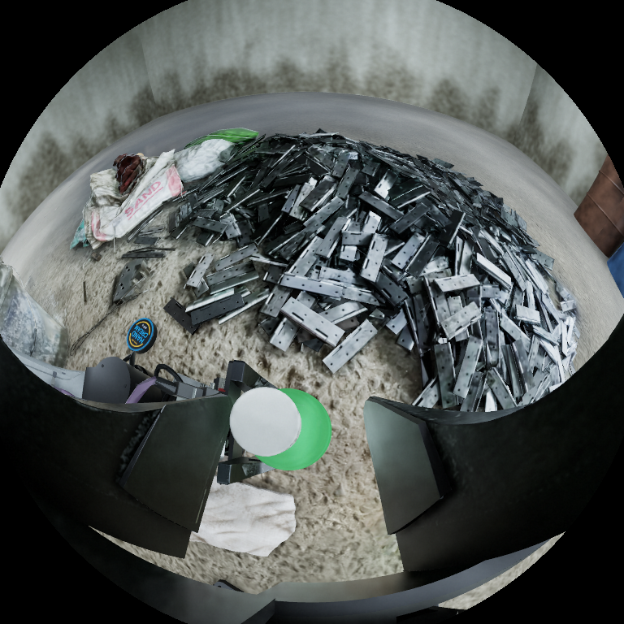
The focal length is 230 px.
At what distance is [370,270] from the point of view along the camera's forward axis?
1.532 ft

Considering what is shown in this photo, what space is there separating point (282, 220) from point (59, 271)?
3.574ft

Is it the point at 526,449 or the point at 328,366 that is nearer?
the point at 526,449

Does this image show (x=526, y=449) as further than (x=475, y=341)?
No

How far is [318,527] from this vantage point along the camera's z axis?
26.6 centimetres

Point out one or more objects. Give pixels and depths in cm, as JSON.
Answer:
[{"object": "grey steel hinge", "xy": [216, 309], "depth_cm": 46.6}]

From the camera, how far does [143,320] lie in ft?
1.478

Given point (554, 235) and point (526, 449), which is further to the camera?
point (554, 235)

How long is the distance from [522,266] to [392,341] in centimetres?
61.4

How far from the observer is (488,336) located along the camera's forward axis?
0.385 m

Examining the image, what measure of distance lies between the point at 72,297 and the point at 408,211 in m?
1.129

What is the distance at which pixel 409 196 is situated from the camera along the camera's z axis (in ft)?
1.715

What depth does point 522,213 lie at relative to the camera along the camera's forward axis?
790 mm

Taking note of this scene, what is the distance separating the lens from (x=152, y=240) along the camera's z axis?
61.7 centimetres

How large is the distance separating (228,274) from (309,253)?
20.0 cm

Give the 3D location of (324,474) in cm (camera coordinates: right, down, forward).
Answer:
(2.1, 26.9, 31.9)

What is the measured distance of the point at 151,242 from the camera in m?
0.614

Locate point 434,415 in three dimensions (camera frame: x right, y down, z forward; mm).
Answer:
(31, 26, 49)
